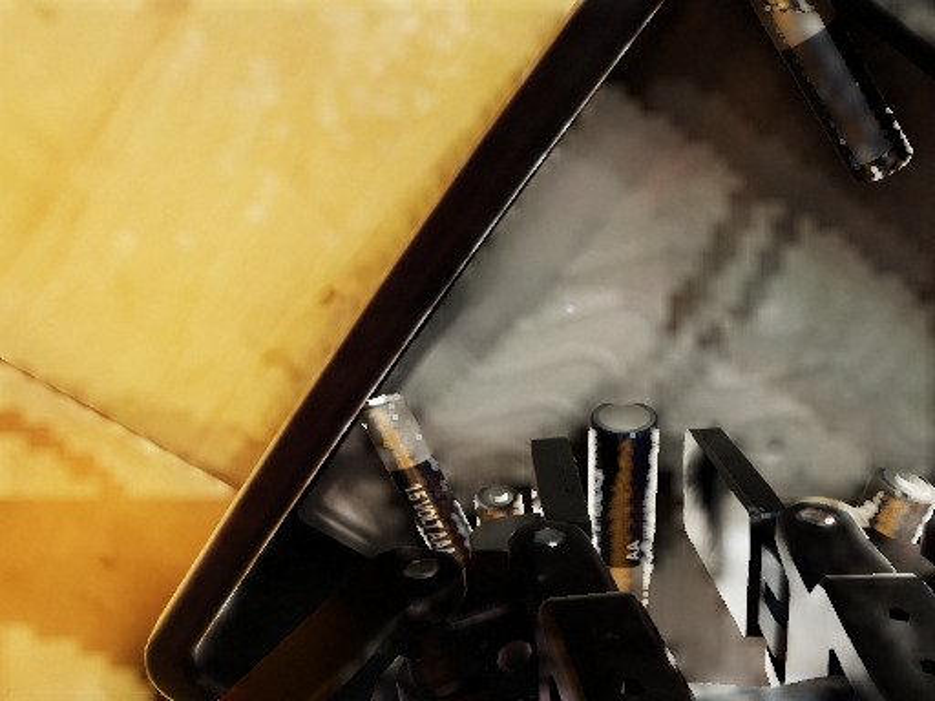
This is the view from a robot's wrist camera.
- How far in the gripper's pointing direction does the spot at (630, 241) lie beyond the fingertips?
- 0.5cm
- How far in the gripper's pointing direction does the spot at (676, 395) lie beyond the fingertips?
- 0.8cm
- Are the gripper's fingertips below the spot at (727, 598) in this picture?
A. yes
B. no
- B.
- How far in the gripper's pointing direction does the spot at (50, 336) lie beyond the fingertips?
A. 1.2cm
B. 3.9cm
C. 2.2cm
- C.
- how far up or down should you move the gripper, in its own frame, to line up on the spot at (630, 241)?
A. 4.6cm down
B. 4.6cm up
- B.
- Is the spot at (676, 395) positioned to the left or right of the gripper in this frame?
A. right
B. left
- A.
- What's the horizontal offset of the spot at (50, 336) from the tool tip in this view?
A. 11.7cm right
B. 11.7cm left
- B.
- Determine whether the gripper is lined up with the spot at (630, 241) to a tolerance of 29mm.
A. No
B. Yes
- A.
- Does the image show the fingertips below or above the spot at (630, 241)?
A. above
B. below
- B.
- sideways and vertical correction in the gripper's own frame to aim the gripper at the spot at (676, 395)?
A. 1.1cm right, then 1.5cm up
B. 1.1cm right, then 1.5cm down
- A.
